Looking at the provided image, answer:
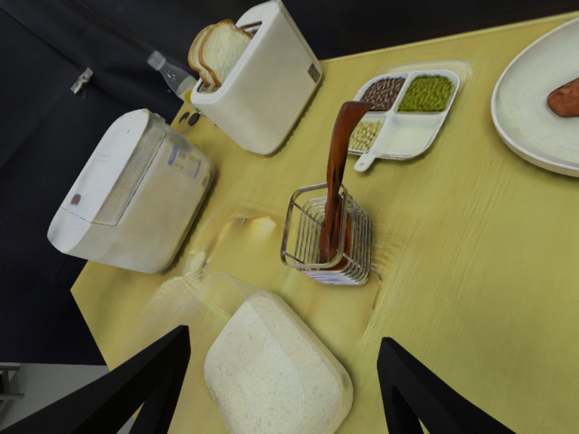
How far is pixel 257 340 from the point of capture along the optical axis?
0.370 m

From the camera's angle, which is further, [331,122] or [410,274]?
[331,122]

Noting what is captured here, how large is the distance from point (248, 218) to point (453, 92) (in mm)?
377

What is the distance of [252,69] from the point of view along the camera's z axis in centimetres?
46.3

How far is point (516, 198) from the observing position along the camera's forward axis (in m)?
0.301

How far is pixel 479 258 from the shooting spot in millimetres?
297

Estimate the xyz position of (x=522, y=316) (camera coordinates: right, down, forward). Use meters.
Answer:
(0.213, 0.091, 0.260)

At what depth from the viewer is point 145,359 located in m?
0.075

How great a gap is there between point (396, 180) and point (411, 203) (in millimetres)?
43

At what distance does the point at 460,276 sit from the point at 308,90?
1.390ft

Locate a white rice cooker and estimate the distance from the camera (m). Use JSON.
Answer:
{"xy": [130, 212], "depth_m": 0.499}

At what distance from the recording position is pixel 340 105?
0.519m

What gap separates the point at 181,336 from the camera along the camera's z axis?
94 millimetres

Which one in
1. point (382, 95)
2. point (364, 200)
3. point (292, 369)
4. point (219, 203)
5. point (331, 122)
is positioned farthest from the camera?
point (219, 203)

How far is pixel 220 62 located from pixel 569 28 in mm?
453

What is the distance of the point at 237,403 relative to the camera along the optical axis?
350 millimetres

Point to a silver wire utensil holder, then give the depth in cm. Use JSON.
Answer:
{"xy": [359, 270], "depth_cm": 32.1}

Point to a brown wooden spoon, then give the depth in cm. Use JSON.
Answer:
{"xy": [350, 114], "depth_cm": 23.1}

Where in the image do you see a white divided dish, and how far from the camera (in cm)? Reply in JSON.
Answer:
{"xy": [421, 129], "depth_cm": 39.8}

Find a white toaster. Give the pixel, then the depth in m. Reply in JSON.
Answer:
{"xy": [260, 126], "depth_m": 0.509}

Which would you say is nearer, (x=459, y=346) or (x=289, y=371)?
(x=459, y=346)

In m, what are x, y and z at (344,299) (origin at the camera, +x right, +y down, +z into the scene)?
(0.070, 0.105, 0.361)
